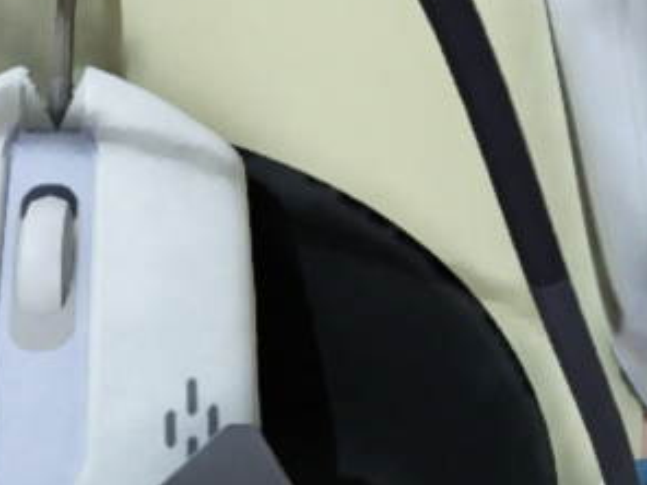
**Question:** the depth at the point at <425, 372>? Reply in plain English.
**Answer:** I'd say 14.4 centimeters.

**Question:** Would the point at <315, 459> be more than 5.7 centimeters from the camera in this shot? Write 1 for yes and 0 for no.
**Answer:** 1

**Question:** Work out how far the point at <46, 392> is from the camera's viewpoint. Reply in plain English.
**Answer:** Roughly 10.1 centimeters.

